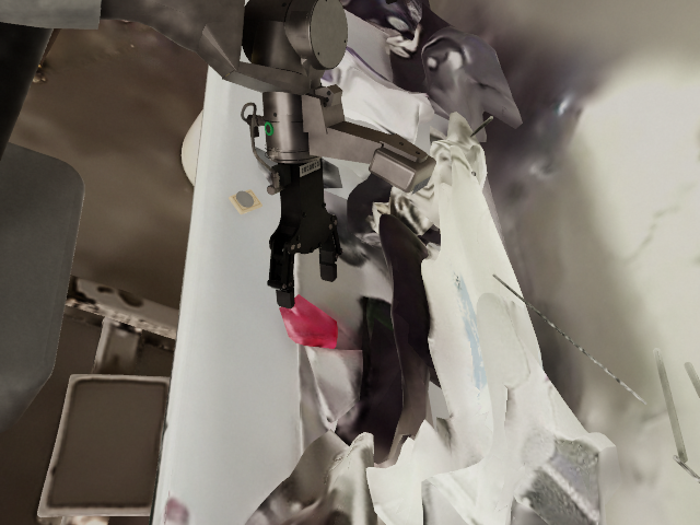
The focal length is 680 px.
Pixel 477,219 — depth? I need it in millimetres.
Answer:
674 mm.
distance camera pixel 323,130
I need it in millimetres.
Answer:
634 mm.
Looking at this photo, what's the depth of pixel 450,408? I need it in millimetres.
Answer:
652 mm.
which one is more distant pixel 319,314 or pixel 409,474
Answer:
Pixel 319,314.
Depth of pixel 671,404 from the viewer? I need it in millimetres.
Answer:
730 mm.
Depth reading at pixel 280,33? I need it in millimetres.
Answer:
604 mm.
